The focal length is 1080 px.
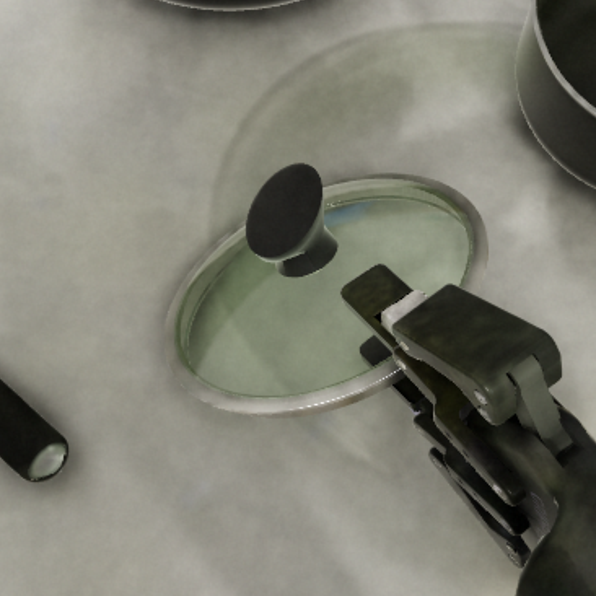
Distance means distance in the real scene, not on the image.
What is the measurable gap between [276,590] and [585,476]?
0.620 ft

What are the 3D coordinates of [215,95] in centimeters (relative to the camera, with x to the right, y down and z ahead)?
(-4.3, -10.6, 56.6)

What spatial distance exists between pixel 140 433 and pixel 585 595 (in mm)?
244

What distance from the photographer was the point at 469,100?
561mm

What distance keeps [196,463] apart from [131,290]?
9.3 centimetres

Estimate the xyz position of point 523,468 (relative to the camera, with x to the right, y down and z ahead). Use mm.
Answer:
(72, 54, 343)

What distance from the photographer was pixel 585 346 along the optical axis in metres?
0.510

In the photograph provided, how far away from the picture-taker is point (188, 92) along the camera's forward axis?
1.863ft

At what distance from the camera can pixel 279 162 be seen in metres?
0.551

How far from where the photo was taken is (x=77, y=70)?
0.574 m

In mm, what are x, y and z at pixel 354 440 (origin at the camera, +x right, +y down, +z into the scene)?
(26, 66, 496)

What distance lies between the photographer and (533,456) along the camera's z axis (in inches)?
13.13

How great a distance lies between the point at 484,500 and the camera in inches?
15.10

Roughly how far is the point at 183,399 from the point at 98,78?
184mm

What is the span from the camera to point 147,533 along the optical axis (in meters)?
0.483

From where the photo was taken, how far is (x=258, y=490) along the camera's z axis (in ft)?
1.603
